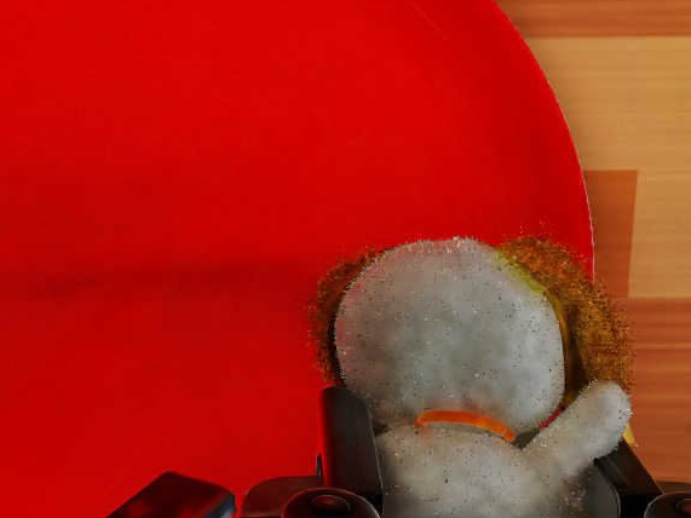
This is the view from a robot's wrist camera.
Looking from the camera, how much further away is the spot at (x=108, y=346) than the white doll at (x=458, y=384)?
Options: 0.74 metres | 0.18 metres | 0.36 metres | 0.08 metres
0.08 metres
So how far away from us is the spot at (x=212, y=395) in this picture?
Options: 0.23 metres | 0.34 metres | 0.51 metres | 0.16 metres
0.23 metres
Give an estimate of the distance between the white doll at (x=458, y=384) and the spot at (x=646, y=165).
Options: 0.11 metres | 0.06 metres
0.11 metres
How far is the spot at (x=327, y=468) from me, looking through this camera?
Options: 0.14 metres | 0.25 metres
0.14 metres
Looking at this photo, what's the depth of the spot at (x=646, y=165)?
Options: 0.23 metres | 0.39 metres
0.23 metres
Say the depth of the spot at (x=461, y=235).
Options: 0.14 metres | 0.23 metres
0.23 metres
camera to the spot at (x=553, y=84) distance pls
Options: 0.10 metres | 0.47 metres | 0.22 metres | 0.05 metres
0.22 metres
